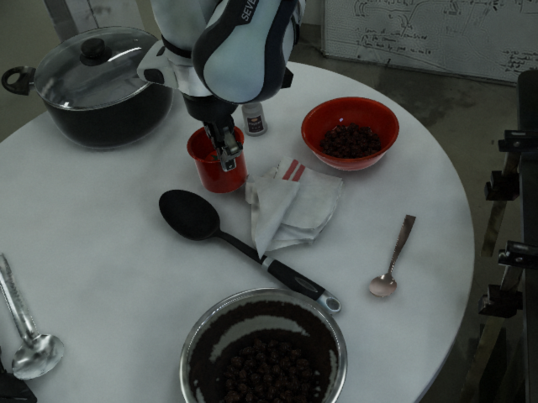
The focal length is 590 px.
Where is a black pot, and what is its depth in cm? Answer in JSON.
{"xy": [85, 127], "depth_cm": 104.5}
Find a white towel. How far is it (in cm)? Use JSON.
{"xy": [296, 199], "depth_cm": 89.6}
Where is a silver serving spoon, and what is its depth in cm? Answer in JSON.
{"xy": [49, 353], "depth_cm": 81.5}
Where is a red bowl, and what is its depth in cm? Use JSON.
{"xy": [386, 126], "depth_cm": 100.9}
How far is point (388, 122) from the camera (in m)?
1.00
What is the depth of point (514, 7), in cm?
202.0
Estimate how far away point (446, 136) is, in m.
2.06
